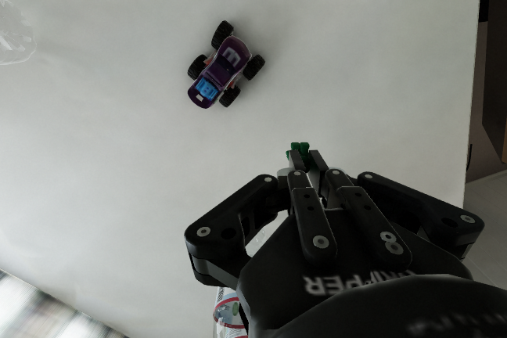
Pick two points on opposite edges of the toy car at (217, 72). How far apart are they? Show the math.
True size: about 7.5 cm
Edge pixels: (193, 102), (243, 42)
Apparent size = sqrt((243 - 193)^2 + (102 - 42)^2) = 78 px
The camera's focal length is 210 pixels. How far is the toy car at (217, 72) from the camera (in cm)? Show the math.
Depth = focal length * true size / apparent size = 210 * 7.5 / 78 = 20.2 cm
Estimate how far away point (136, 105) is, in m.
0.246
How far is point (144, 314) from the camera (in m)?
0.466
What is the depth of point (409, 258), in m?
0.068
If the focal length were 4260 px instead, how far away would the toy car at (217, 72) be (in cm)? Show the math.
Depth = focal length * true size / apparent size = 4260 * 7.5 / 78 = 409.6 cm
